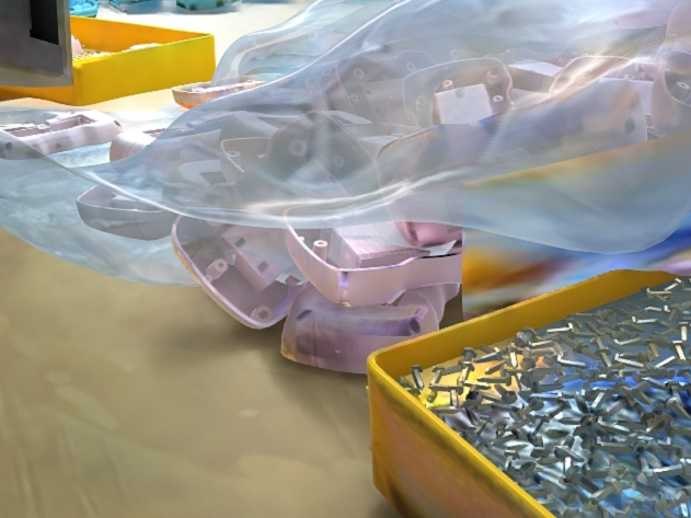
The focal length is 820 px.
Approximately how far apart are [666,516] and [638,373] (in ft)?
0.152

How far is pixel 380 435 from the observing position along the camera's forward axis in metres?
0.208

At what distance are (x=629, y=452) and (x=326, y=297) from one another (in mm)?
125

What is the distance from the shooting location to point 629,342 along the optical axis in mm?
226

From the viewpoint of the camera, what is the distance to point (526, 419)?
19.9 cm

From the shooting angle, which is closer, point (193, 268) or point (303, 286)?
point (193, 268)

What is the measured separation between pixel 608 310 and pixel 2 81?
182mm

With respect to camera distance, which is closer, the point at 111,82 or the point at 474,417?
the point at 474,417

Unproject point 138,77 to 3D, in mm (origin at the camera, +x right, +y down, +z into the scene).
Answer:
(-162, -142, 637)

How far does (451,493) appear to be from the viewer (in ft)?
0.601

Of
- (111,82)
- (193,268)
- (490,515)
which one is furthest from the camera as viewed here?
(111,82)

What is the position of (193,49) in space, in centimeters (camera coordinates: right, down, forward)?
(-12.6, -17.3, 67.4)

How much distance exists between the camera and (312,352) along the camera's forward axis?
0.924 ft

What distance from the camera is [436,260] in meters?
0.284

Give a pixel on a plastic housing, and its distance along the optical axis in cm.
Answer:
(265, 307), 30.8 cm

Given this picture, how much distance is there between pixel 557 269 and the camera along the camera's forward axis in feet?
0.801

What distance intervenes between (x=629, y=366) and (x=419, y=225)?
90 mm

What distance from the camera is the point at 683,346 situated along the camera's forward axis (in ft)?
0.729
